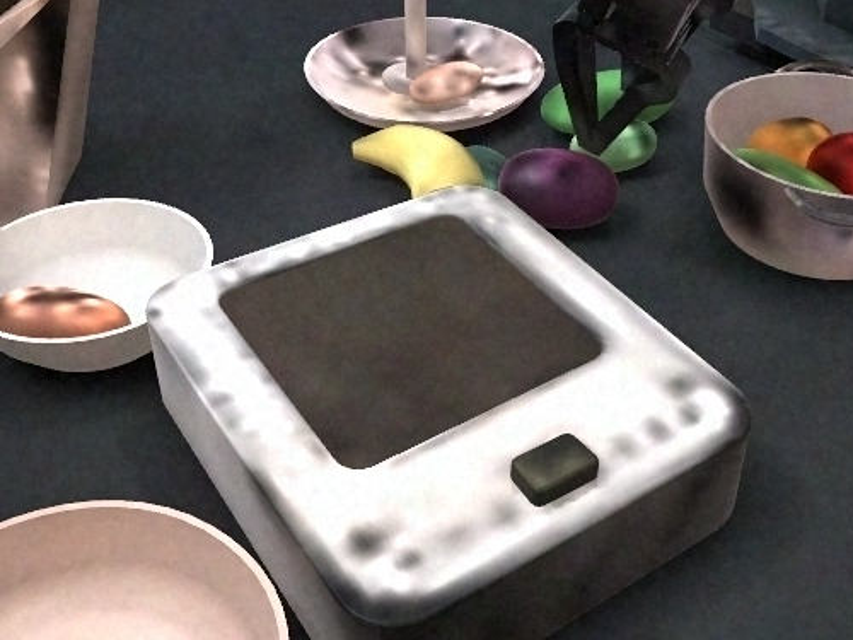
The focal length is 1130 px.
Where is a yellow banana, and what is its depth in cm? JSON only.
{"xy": [420, 157], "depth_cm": 54.1}
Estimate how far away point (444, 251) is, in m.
0.453
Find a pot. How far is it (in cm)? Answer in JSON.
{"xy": [840, 248], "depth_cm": 50.0}
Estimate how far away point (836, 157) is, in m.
0.537
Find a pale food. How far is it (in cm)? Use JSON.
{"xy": [447, 82], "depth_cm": 63.3}
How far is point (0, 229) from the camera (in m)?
0.473
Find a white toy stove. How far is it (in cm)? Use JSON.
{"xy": [418, 465], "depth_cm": 35.4}
